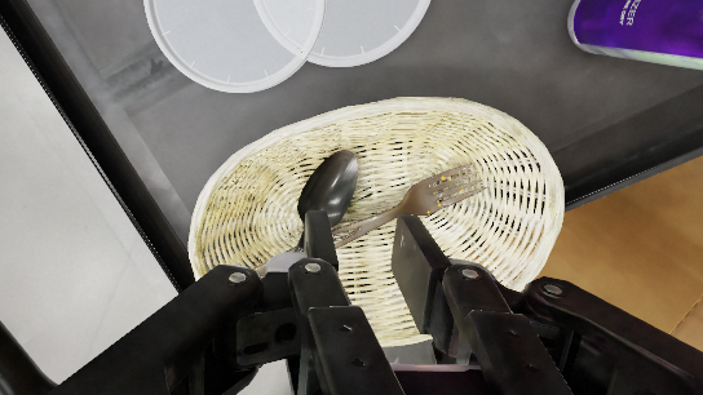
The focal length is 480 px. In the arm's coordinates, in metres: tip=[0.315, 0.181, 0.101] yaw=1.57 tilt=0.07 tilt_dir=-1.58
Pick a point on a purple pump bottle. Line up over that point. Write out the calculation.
Purple pump bottle: at (677, 26)
Where the gripper would land: (338, 134)
Error right in the picture ≈ 0.142 m
Error up in the picture ≈ 0.078 m
Picture right, in the arm's axes = (cos(yaw), sin(yaw)) = (cos(1.57), sin(1.57)) = (0.001, 1.000)
Picture up, in the arm's axes = (-sin(yaw), cos(yaw)) = (-1.000, 0.001)
Move = error right × picture right + error up × picture up = 0.142 × (0.001, 1.000) + 0.078 × (-1.000, 0.001) = (-0.078, 0.142) m
Target = tip + move = (0.315, 0.181) + (-0.078, 0.142) = (0.237, 0.323) m
Distance to move = √((-0.078)² + 0.142²) = 0.162 m
Lined up before the move (within 0.02 m)? 0.162 ≥ 0.02, so no
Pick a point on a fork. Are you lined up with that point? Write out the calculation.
Fork: at (423, 200)
Where the gripper would land: (338, 134)
Error right in the picture ≈ 0.064 m
Error up in the picture ≈ -0.047 m
Picture right, in the arm's axes = (cos(yaw), sin(yaw)) = (cos(1.57), sin(1.57)) = (0.001, 1.000)
Picture up, in the arm's axes = (-sin(yaw), cos(yaw)) = (-1.000, 0.001)
Move = error right × picture right + error up × picture up = 0.064 × (0.001, 1.000) + (-0.047) × (-1.000, 0.001) = (0.047, 0.064) m
Target = tip + move = (0.315, 0.181) + (0.047, 0.064) = (0.362, 0.245) m
Distance to move = √(0.047² + 0.064²) = 0.079 m
Lined up (within 0.02 m)? 0.079 ≥ 0.02, so no
